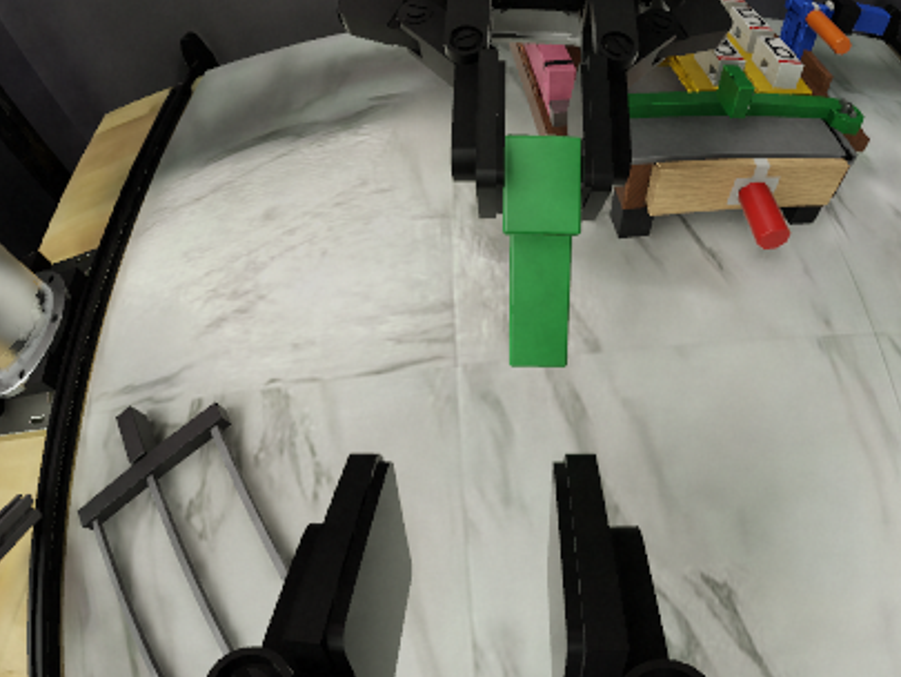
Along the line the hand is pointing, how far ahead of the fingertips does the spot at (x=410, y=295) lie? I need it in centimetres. about 28 cm
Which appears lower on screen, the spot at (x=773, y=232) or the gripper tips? the gripper tips
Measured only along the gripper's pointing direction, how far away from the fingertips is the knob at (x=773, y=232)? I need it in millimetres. about 237 mm
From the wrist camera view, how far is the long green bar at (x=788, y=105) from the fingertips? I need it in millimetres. about 364 mm
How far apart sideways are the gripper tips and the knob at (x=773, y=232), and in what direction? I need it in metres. 0.16 m right
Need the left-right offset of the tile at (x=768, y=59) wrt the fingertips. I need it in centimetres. 18 cm right
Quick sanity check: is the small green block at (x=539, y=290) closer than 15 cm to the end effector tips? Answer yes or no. yes
